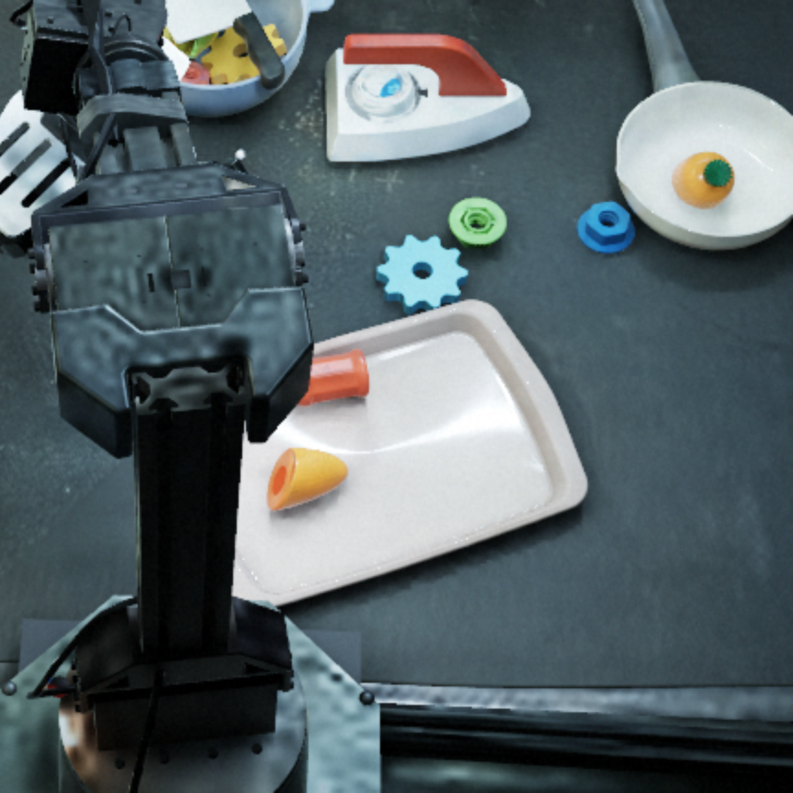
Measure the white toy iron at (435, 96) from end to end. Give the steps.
Real span ≈ 12.1 cm
Opposite edges: (326, 99), (522, 95)
Span in the image = sqrt((522 - 326)^2 + (99 - 95)^2) = 196 px
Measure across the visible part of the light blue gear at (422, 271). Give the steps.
Real span ≈ 4.7 cm
Opposite edges: (385, 283), (458, 261)
Span in the image = sqrt((458 - 385)^2 + (283 - 261)^2) = 76 px
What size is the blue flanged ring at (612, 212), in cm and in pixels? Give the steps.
Real span ≈ 3.2 cm
Opposite edges: (587, 209), (625, 247)
Span in the image = sqrt((625 - 587)^2 + (247 - 209)^2) = 54 px
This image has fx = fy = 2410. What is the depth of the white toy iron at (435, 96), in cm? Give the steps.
Distance = focal length * real span / span in the image = 2410 * 12.1 / 196 = 148.8 cm
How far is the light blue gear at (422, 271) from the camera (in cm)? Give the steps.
Distance = focal length * real span / span in the image = 2410 * 4.7 / 76 = 149.0 cm
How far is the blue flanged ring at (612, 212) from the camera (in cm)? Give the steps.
Distance = focal length * real span / span in the image = 2410 * 3.2 / 54 = 142.8 cm
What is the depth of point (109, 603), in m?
1.317
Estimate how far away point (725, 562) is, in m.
1.352
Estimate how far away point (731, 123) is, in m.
1.502
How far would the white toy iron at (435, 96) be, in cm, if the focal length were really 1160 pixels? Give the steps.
Distance = focal length * real span / span in the image = 1160 * 12.1 / 196 = 71.6 cm
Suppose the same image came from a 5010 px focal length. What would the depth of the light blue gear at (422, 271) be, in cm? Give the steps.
Distance = focal length * real span / span in the image = 5010 * 4.7 / 76 = 309.8 cm
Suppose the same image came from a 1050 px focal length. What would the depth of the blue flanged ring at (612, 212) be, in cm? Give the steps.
Distance = focal length * real span / span in the image = 1050 * 3.2 / 54 = 62.2 cm
